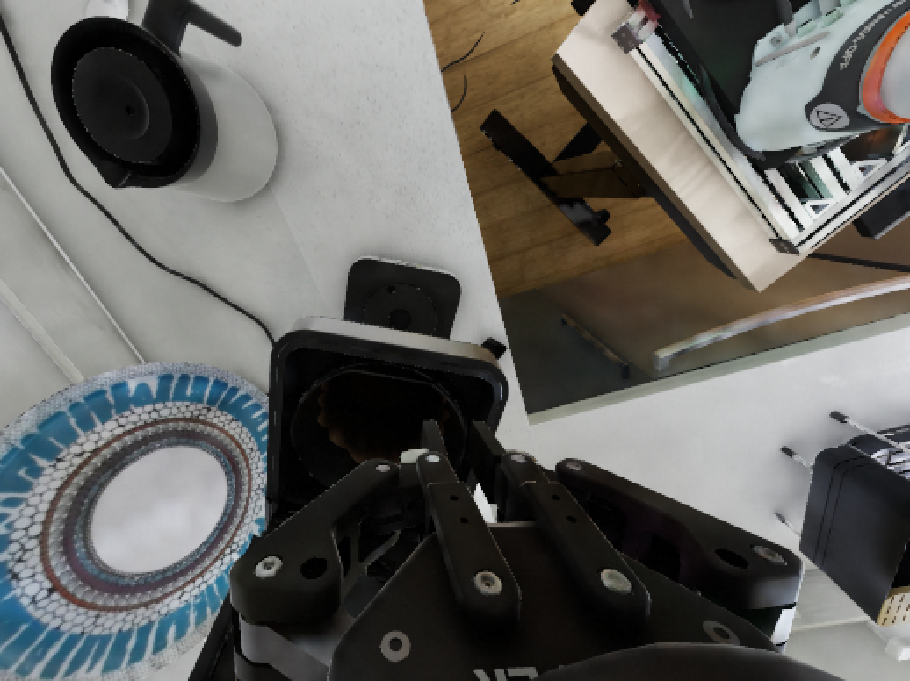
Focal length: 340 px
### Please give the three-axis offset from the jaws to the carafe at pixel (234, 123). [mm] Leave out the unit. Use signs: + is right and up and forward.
-196, +253, +259

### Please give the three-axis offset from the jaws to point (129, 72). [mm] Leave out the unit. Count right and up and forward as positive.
-254, +261, +188

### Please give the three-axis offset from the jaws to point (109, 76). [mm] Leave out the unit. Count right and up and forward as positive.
-273, +259, +191

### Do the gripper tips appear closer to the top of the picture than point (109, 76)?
no

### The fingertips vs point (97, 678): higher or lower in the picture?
higher

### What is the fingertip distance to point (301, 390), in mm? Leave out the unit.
152

